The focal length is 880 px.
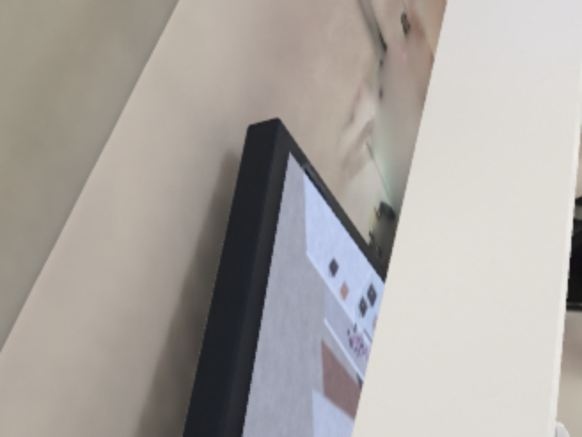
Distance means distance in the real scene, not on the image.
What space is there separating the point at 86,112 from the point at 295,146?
14.0 cm

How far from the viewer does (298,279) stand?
49.0 centimetres

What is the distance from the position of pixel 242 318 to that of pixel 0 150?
13.4cm

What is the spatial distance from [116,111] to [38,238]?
0.273 ft

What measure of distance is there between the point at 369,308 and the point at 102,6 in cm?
25.8

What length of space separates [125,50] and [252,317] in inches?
5.90

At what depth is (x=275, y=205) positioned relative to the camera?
0.487 metres

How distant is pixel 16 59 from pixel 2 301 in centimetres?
10.3

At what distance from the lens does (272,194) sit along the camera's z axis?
1.595ft

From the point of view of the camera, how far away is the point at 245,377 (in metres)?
0.420

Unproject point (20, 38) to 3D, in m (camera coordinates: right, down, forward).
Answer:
(-0.116, -0.077, 0.389)

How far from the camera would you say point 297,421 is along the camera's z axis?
1.489 ft

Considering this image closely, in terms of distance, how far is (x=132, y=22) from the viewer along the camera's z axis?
46.1 centimetres

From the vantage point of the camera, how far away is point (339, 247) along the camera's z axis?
1.814 feet

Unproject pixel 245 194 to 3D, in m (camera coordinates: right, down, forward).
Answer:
(-0.024, -0.013, 0.485)

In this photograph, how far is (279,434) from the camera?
435mm

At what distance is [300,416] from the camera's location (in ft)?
1.505

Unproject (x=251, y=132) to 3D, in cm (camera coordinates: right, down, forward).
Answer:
(-2.3, -5.0, 51.8)
